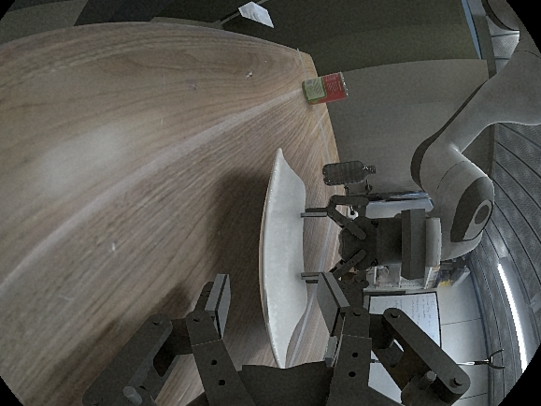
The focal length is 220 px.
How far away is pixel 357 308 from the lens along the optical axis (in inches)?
3.55

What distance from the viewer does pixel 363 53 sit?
4.538ft

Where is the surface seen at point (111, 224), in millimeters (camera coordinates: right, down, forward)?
(-87, 12, 96)

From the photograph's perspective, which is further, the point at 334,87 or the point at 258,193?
the point at 334,87

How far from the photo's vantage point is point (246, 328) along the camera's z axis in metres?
0.200

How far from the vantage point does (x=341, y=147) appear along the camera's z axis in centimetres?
190.4

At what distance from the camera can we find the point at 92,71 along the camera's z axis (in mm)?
79

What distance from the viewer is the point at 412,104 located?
143.0 centimetres

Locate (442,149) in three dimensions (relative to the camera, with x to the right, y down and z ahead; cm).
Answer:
(28.1, -8.5, 26.9)

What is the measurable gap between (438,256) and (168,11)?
1772mm

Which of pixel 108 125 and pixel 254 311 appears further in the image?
pixel 254 311

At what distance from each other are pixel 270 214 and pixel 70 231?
168 millimetres

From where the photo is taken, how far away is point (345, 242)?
0.302 m

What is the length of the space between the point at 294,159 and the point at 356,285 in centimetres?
22.7

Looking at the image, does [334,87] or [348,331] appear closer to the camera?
[348,331]

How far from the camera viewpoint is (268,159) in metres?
0.274

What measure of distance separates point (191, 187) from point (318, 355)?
528 mm
